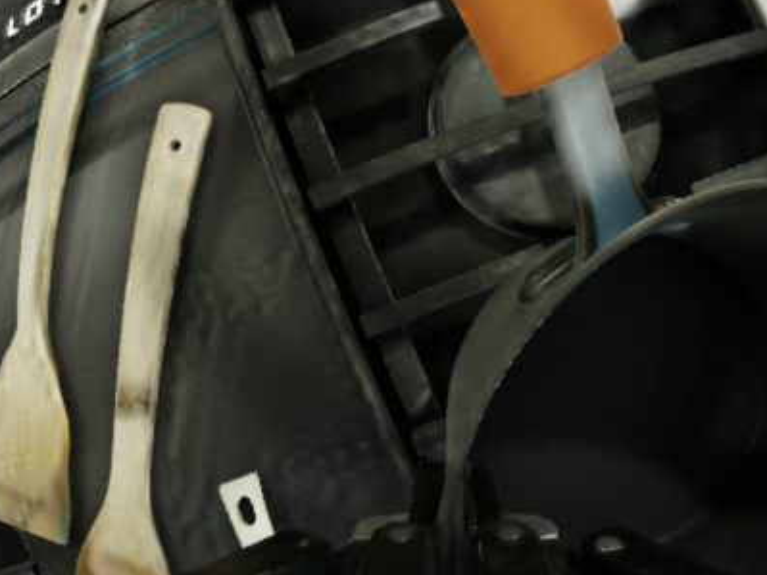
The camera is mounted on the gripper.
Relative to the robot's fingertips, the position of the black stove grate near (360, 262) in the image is higher.
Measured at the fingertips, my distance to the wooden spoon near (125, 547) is 8.3 inches.
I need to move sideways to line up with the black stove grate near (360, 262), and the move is 1.7 inches to the left.
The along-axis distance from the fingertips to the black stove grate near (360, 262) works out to 5.0 inches.
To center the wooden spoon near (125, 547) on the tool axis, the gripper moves 6.6 inches to the left and 3.5 inches down.
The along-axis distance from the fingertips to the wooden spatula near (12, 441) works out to 3.7 inches.
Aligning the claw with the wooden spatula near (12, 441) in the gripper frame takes 9.2 inches to the left and 1.4 inches down.
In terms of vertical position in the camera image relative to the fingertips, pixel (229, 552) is further down.
